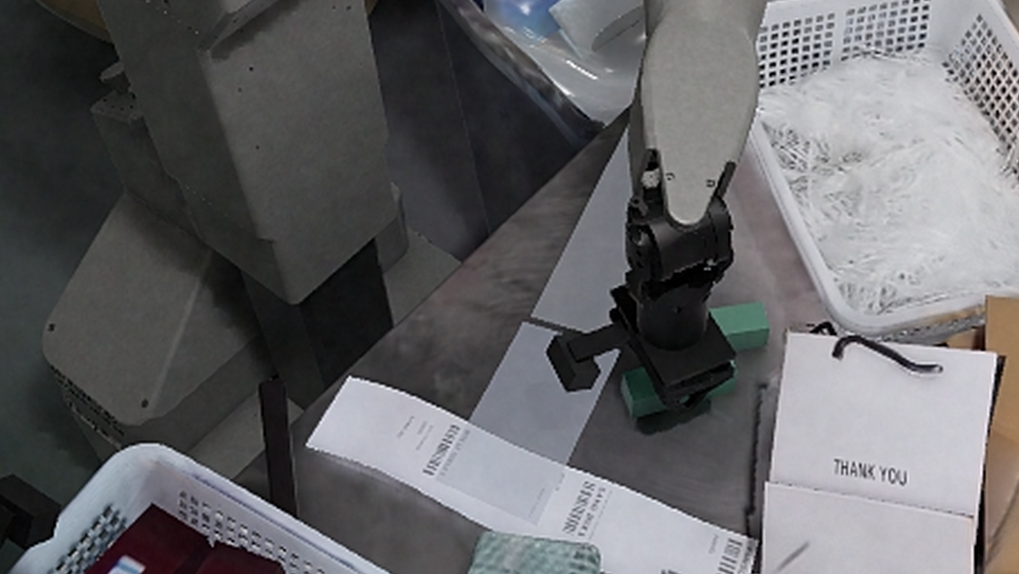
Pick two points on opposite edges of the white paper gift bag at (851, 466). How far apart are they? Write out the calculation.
Real span ≈ 16.5 cm
Edges: (771, 455), (980, 486)
Apparent span = √((980 - 771)² + (486 - 455)²) = 211 px
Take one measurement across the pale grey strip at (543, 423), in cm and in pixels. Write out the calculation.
Real span ≈ 9.4 cm
Edges: (484, 394), (577, 439)
Apparent span = √((577 - 484)² + (439 - 394)²) = 103 px
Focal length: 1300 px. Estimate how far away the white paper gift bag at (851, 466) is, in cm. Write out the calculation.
Distance = focal length · real span / apparent span = 1300 · 16.5 / 211 = 101.7 cm
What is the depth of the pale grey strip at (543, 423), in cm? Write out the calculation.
Distance = focal length · real span / apparent span = 1300 · 9.4 / 103 = 118.6 cm
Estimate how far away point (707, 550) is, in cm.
107.4
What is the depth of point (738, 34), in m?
1.00
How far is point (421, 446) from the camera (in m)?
1.13
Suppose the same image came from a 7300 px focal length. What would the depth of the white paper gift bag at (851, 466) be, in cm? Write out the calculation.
Distance = focal length · real span / apparent span = 7300 · 16.5 / 211 = 570.9 cm
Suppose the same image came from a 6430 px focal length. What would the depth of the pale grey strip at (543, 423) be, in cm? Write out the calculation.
Distance = focal length · real span / apparent span = 6430 · 9.4 / 103 = 586.8 cm
